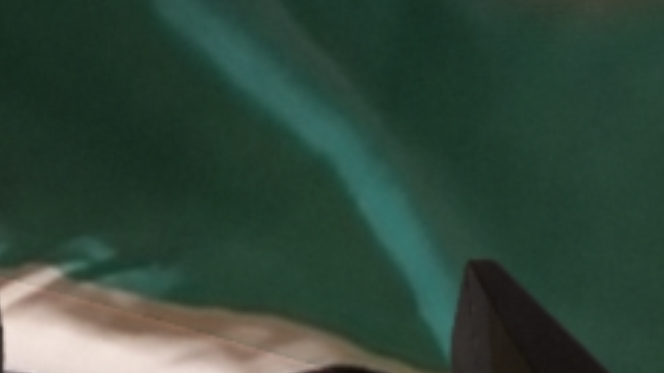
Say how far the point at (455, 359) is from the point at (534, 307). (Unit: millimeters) About 20 mm apart.
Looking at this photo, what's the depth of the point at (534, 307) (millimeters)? Roughly 116 mm.
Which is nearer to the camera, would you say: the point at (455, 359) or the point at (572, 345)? It looks like the point at (572, 345) is nearer.
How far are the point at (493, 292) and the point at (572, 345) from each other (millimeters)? It comes to 12 mm.
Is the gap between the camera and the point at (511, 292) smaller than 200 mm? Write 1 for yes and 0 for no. 1
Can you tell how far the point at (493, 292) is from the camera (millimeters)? About 119 mm from the camera.
